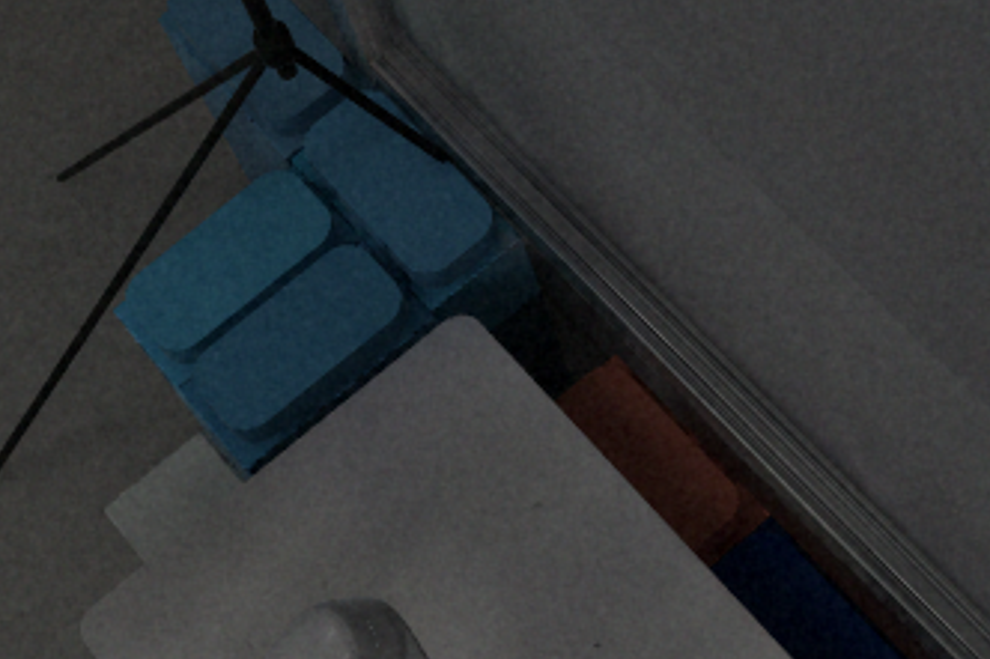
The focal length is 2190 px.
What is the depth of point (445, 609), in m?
2.471
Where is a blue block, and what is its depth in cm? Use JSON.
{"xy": [427, 228], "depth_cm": 269.6}
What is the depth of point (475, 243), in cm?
267.7
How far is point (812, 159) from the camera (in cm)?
184.2
